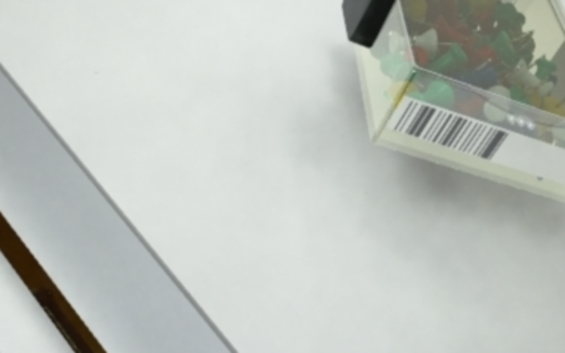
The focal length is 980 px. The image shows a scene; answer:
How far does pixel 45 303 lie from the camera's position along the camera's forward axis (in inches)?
12.55

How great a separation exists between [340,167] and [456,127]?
0.043 metres

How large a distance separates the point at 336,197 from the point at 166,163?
0.049 m

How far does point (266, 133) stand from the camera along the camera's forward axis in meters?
0.284

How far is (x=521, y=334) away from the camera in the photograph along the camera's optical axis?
10.27 inches

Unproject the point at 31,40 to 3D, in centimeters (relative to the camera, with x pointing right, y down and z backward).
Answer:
(-6.7, -3.6, -27.3)

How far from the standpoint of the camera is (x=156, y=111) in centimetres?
27.1

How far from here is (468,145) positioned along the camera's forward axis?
0.854 ft

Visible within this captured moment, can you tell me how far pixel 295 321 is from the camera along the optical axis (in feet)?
0.760

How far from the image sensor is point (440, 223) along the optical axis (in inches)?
11.22

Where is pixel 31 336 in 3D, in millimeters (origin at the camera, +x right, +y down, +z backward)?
(-66, 42, -268)

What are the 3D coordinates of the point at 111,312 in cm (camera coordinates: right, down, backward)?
(-4.2, 3.4, -24.8)

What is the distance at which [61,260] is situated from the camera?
0.849 ft

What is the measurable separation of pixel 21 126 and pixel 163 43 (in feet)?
0.184

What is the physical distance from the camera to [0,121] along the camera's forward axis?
0.872 feet
